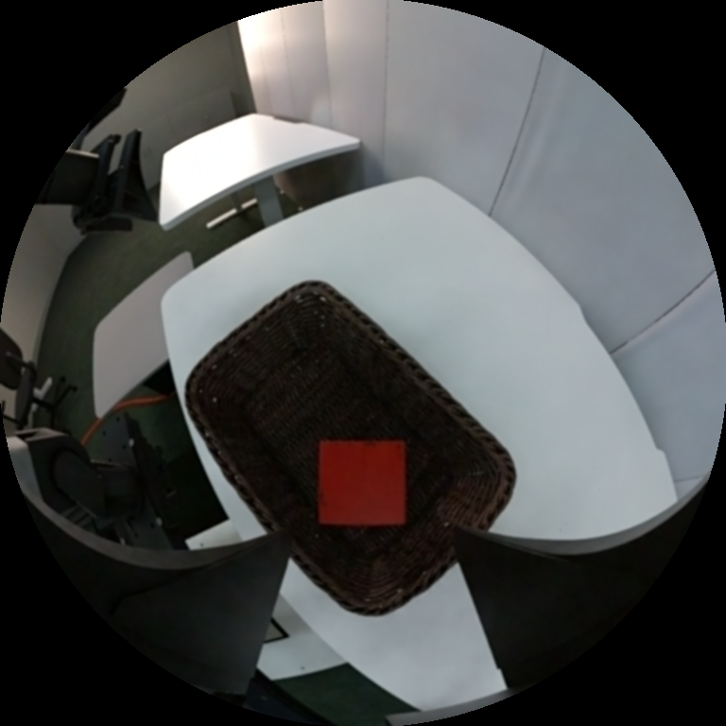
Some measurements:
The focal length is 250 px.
The red cube @ column 361, row 475 lies at roughly 0.134 m from the camera.
The camera sees the dark brown wicker basket @ column 299, row 406 at a depth of 0.252 m.
Checking the point at column 255, row 395 against the point at column 527, row 385, the farther from the camera turns out to be the point at column 527, row 385.
From the lens, the point at column 530, row 146 is about 0.257 m away.
